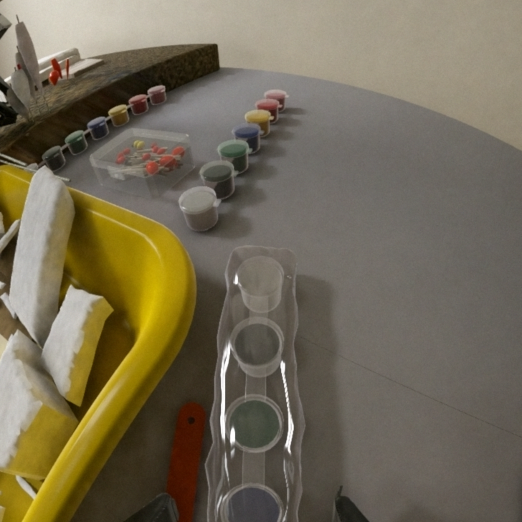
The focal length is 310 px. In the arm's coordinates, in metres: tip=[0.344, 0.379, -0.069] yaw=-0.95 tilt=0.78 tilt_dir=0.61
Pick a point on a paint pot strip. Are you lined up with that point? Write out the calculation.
Paint pot strip: pixel (196, 215)
Spot straight below the gripper: (255, 508)
Error right in the image: about -0.042 m
Error up in the image: about 0.146 m
Image right, in the arm's axes = (cos(yaw), sin(yaw)) = (cos(-0.95), sin(-0.95)) = (0.582, -0.813)
Image up, in the arm's axes = (-sin(yaw), cos(yaw)) = (0.813, 0.582)
Move = error right * image right + error up * image up = -0.042 * (0.582, -0.813) + 0.146 * (0.813, 0.582) = (0.094, 0.119) m
Goal = tip + move = (0.344, 0.379) + (0.094, 0.119) = (0.438, 0.498) m
Length of the move = sqrt(0.094^2 + 0.119^2) = 0.152 m
Lined up (within 0.02 m)? 0.152 >= 0.02, so no
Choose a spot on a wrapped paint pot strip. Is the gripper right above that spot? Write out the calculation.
Wrapped paint pot strip: pixel (246, 419)
Spot straight below the gripper: (255, 508)
Error right in the image: about -0.004 m
Error up in the image: about 0.031 m
Image right, in the arm's axes = (cos(yaw), sin(yaw)) = (cos(-0.95), sin(-0.95)) = (0.582, -0.813)
Image up, in the arm's axes = (-sin(yaw), cos(yaw)) = (0.813, 0.582)
Move = error right * image right + error up * image up = -0.004 * (0.582, -0.813) + 0.031 * (0.813, 0.582) = (0.023, 0.021) m
Goal = tip + move = (0.344, 0.379) + (0.023, 0.021) = (0.367, 0.400) m
Length of the move = sqrt(0.023^2 + 0.021^2) = 0.031 m
Lined up (within 0.02 m)? 0.031 >= 0.02, so no
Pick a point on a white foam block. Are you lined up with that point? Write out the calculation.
White foam block: pixel (12, 404)
Spot straight below the gripper: (255, 508)
Error right in the image: about -0.104 m
Error up in the image: about 0.021 m
Image right, in the arm's axes = (cos(yaw), sin(yaw)) = (cos(-0.95), sin(-0.95)) = (0.582, -0.813)
Image up, in the arm's axes = (-sin(yaw), cos(yaw)) = (0.813, 0.582)
Move = error right * image right + error up * image up = -0.104 * (0.582, -0.813) + 0.021 * (0.813, 0.582) = (-0.043, 0.097) m
Goal = tip + move = (0.344, 0.379) + (-0.043, 0.097) = (0.301, 0.476) m
Length of the move = sqrt((-0.043)^2 + 0.097^2) = 0.106 m
Lined up (within 0.02 m)? 0.106 >= 0.02, so no
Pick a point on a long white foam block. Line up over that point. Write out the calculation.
Long white foam block: pixel (46, 206)
Spot straight below the gripper: (255, 508)
Error right in the image: about -0.111 m
Error up in the image: about 0.114 m
Image right, in the arm's axes = (cos(yaw), sin(yaw)) = (cos(-0.95), sin(-0.95)) = (0.582, -0.813)
Image up, in the arm's axes = (-sin(yaw), cos(yaw)) = (0.813, 0.582)
Move = error right * image right + error up * image up = -0.111 * (0.582, -0.813) + 0.114 * (0.813, 0.582) = (0.028, 0.157) m
Goal = tip + move = (0.344, 0.379) + (0.028, 0.157) = (0.372, 0.536) m
Length of the move = sqrt(0.028^2 + 0.157^2) = 0.159 m
Lined up before the move (within 0.02 m)? 0.159 >= 0.02, so no
